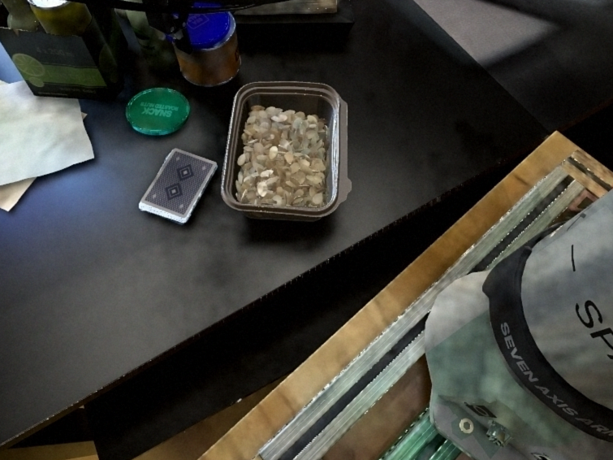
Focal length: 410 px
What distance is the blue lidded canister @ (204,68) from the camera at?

0.538 metres

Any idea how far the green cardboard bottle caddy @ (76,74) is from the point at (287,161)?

0.311 metres

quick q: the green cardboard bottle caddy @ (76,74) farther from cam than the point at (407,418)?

Yes

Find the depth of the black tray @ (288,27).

0.623 metres

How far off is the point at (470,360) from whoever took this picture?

0.290 metres

